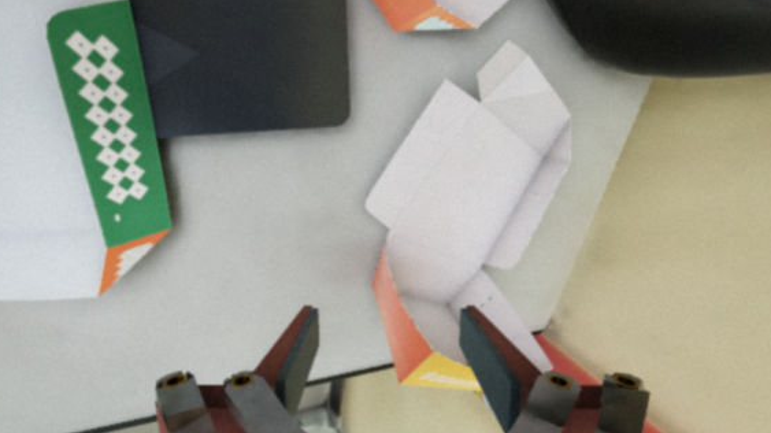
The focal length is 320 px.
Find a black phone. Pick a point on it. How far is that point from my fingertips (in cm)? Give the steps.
Where the fingertips would meet: at (388, 320), depth: about 16.6 cm
Black phone: at (267, 45), depth: about 16.1 cm
Ahead = object depth - fingertip depth = 16.1 - 16.6 = -0.5 cm
Right of the fingertips: about -6.0 cm
Down from the fingertips: about -13.7 cm
Total distance = sqrt(ahead^2 + right^2 + down^2) = sqrt((-0.5)^2 + (-6.0)^2 + (-13.7)^2) = 15.0 cm
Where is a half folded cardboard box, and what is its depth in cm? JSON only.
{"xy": [488, 181], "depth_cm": 24.9}
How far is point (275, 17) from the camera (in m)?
0.157
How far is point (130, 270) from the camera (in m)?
0.194
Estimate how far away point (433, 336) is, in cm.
25.2
